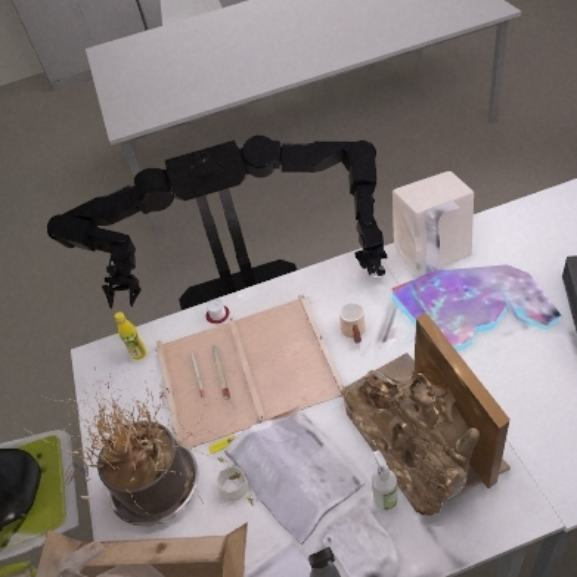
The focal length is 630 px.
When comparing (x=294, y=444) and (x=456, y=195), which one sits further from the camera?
(x=456, y=195)

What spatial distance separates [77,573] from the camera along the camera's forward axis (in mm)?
1449

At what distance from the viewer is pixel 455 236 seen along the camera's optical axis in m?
2.274

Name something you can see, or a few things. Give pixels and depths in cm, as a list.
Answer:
- green white bottle [381,499]: 168.5 cm
- pale wooden board [294,360]: 214.9 cm
- brown craggy sculpture [430,419]: 160.2 cm

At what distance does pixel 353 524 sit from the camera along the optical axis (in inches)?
67.67

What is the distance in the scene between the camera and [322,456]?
1881mm

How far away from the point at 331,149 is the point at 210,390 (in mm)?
943

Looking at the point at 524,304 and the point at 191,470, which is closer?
the point at 191,470

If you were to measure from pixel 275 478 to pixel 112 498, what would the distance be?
0.489 meters

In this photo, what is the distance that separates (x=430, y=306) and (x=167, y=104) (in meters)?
2.040

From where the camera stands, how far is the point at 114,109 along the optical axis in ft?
11.582

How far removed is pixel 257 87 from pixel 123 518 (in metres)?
2.431

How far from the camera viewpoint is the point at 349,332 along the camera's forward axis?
216.1 centimetres

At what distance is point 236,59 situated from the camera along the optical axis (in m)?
3.717

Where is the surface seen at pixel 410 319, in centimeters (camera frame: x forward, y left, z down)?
(219.6, -42.7, 10.8)

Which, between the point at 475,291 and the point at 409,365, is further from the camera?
the point at 475,291

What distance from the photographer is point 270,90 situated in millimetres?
3419

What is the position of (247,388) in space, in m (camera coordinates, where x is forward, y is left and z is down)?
(2.099, 0.138, 0.335)
